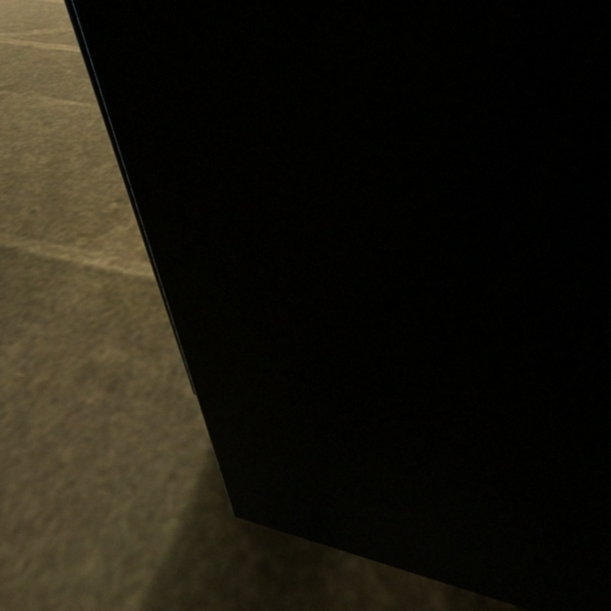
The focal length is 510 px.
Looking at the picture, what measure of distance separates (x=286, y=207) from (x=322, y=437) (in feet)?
0.19

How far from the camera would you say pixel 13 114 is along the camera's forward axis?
1.131 feet

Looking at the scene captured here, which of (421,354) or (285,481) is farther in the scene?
(285,481)

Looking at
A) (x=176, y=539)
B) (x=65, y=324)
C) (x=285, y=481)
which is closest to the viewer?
(x=285, y=481)

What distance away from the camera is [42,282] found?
0.23 m

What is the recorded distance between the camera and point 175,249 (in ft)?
0.26

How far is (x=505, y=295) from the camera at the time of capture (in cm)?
6.5

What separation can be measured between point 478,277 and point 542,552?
82 mm

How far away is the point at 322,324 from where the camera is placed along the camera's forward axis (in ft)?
0.26

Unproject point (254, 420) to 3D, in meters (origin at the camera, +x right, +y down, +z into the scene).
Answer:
(-0.011, 0.025, 0.109)

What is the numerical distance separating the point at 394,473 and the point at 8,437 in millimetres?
141

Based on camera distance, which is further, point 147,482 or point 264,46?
point 147,482

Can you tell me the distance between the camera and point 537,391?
76 mm

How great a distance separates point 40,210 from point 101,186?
0.112ft

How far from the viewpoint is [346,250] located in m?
0.07

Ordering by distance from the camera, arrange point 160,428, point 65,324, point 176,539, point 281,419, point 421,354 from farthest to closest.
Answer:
point 65,324, point 160,428, point 176,539, point 281,419, point 421,354

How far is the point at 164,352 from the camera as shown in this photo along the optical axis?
0.664 ft

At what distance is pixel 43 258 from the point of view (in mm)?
242

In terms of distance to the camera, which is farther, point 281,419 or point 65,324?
point 65,324

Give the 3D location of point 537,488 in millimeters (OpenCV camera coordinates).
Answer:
(43, 34, 95)

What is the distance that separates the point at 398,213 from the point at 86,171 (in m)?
0.28

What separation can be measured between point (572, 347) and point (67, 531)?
15.3 cm

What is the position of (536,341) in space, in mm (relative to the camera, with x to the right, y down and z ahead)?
(32, 5, 69)
